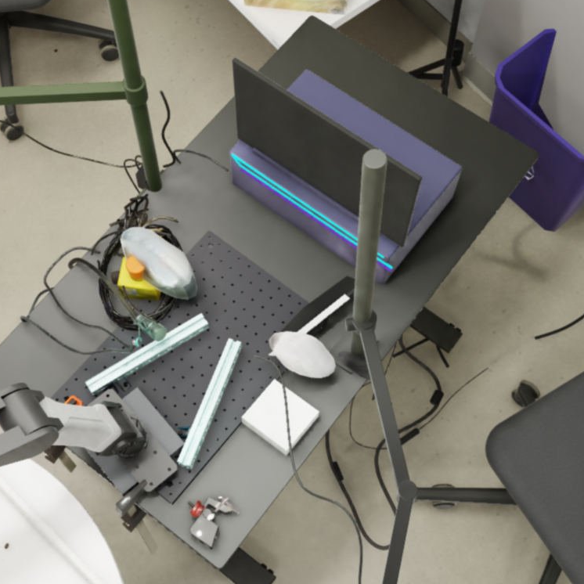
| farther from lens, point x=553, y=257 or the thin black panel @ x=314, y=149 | Point x=553, y=257 |
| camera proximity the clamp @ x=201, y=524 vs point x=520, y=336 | The clamp @ x=201, y=524 |
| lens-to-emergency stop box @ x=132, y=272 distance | 1.79 meters |
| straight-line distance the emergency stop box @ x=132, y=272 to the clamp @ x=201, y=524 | 0.47 meters |
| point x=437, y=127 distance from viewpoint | 2.04 meters |
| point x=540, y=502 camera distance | 2.08 meters |
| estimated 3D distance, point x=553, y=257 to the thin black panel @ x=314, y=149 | 1.33 meters |
